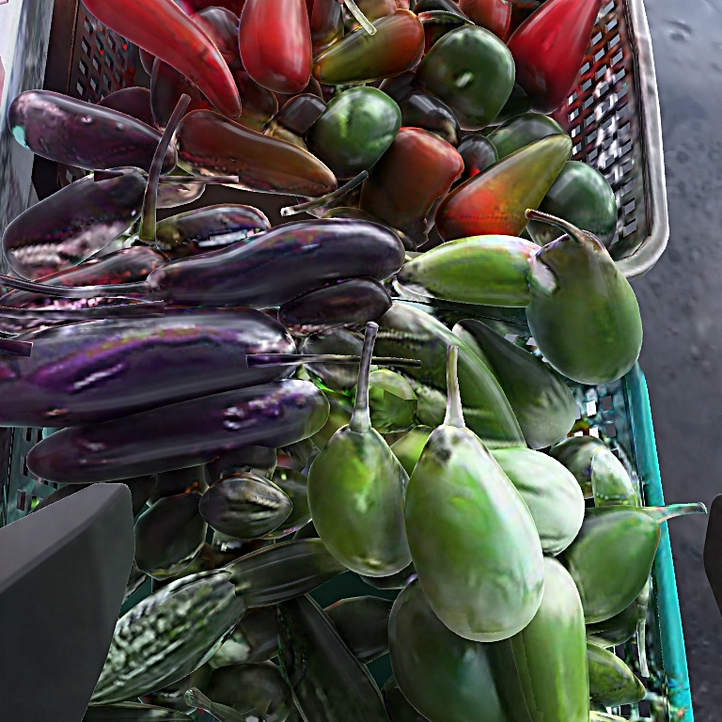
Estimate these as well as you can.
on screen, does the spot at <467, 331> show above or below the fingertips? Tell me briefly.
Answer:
In the image, the spot at <467, 331> is above the fingertips.
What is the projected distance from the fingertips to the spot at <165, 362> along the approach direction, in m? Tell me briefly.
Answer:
0.247 m from the fingertips.
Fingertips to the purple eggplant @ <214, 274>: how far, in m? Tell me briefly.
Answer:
The purple eggplant @ <214, 274> is 0.292 m away.
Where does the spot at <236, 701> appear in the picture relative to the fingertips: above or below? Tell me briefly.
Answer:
The spot at <236, 701> appears below the fingertips in the picture.
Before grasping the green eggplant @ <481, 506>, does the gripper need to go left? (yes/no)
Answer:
no
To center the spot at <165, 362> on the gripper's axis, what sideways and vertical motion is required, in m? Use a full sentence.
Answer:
The gripper should go 0.091 m to the left and 0.064 m down.
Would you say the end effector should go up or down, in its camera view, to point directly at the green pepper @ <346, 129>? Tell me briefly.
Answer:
Up, toward the green pepper @ <346, 129>.
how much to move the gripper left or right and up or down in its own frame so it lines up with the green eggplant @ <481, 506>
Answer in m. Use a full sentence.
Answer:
It's 0.040 m to the right and 0.114 m down in the gripper's frame.
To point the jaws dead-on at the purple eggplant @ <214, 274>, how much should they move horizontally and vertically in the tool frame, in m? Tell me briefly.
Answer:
You'd move 0.075 m to the left and 0.034 m down.
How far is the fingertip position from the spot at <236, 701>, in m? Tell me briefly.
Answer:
0.299 m away.
